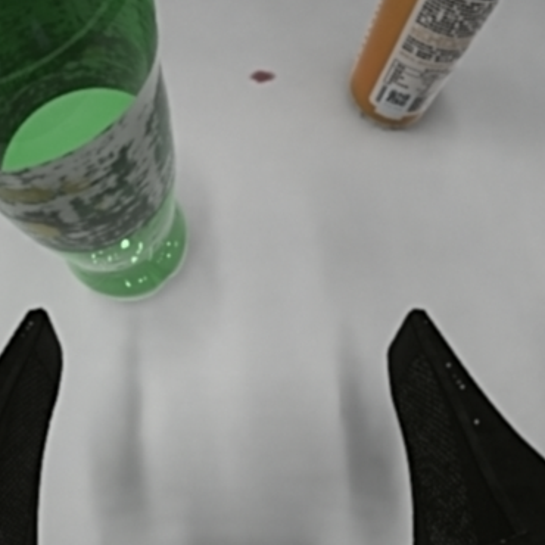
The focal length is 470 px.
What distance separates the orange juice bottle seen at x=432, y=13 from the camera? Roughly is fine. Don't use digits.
Eighteen centimetres
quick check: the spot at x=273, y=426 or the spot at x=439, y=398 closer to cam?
The spot at x=439, y=398
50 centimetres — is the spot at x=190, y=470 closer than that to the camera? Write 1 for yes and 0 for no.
1
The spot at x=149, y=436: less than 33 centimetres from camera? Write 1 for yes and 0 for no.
1
